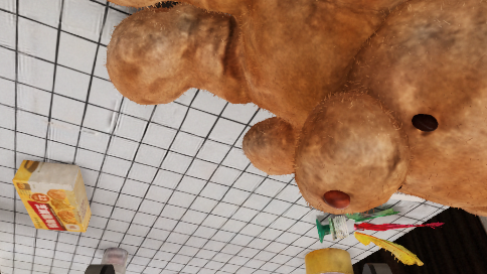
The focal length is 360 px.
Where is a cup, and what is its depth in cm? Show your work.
Location: (115, 254)
Edges: (103, 254), (127, 258)
Span in pixels = √((127 - 103)² + (258 - 254)²) = 24 px
Real span ≈ 4.8 cm
Depth = focal length × real span / span in pixels = 360 × 4.8 / 24 = 72.0 cm
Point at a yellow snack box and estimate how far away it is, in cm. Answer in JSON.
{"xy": [36, 187], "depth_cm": 51.1}
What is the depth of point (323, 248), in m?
0.742
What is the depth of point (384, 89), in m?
0.192
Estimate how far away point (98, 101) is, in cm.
43.7
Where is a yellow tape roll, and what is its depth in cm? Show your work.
Location: (326, 265)
Edges: (305, 267), (351, 267)
Span in pixels = 351 - 305 = 46 px
Real span ≈ 9.3 cm
Depth = focal length × real span / span in pixels = 360 × 9.3 / 46 = 72.8 cm
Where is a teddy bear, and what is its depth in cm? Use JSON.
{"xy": [354, 45], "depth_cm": 21.1}
